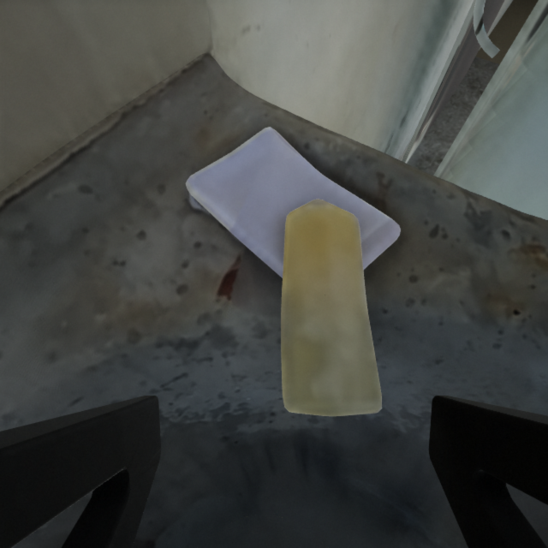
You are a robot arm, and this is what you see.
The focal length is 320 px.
In the comparison of point x=297, y=364 and the pale lilac soap block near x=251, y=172, the gripper's nearest is point x=297, y=364.
Depth aside, aligning with point x=301, y=499 needs a move of 2 cm right and 19 cm down.
The lateral and vertical move bringing the gripper in line with point x=236, y=445 is 4 cm left and 14 cm down.
To bring the tool in line with the yellow soap bar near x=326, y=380, nudge it right.
